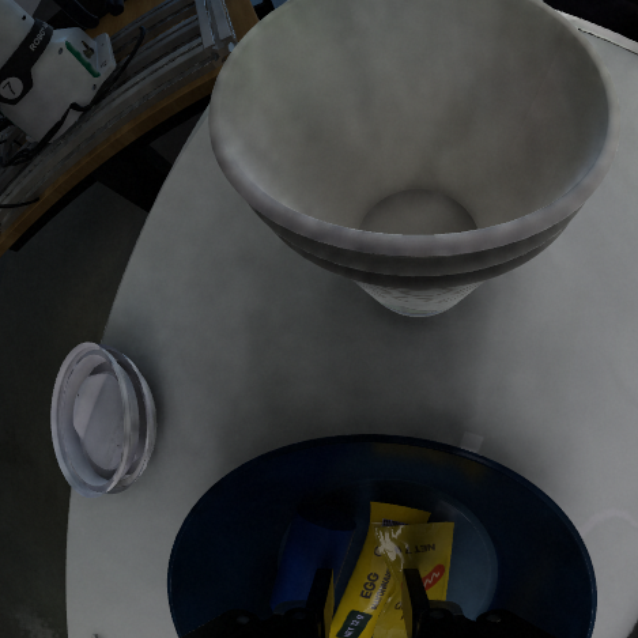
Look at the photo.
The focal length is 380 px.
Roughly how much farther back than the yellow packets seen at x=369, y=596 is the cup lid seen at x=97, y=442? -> The distance from the camera to the cup lid seen at x=97, y=442 exceeds that to the yellow packets seen at x=369, y=596 by 0.05 m.
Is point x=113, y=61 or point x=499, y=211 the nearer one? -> Measured from the camera, the closer of point x=113, y=61 and point x=499, y=211 is point x=499, y=211.
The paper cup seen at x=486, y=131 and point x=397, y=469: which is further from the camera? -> Measured from the camera, the farther of the paper cup seen at x=486, y=131 and point x=397, y=469 is point x=397, y=469.
